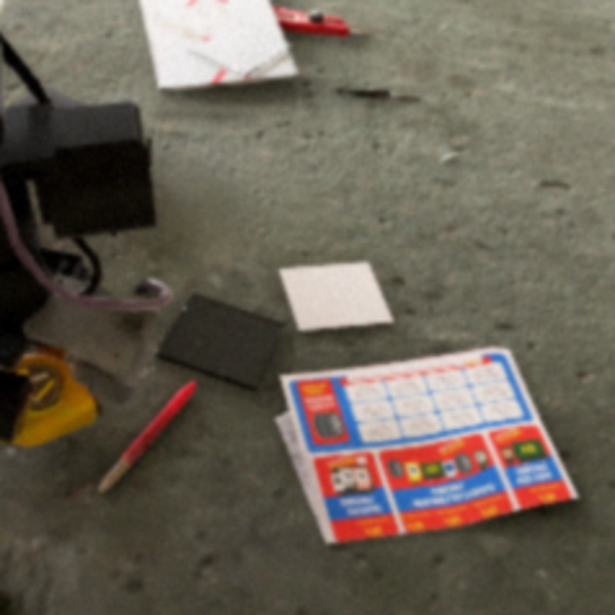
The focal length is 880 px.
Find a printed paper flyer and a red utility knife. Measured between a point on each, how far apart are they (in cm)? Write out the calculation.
Printed paper flyer: at (396, 419), depth ≈ 73.1 cm
Red utility knife: at (303, 19), depth ≈ 115.5 cm
Difference in the image plane ≈ 48.1 cm
Depth difference = 115.5 − 73.1 = 42.4 cm
Straight-line distance = √(difference in the image plane² + depth difference²) = √(48.1² + 42.4²) = 64.1 cm
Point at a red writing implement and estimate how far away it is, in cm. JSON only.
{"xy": [127, 458], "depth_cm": 67.7}
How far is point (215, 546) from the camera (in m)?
0.645
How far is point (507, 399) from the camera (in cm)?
74.8
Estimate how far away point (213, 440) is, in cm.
70.8
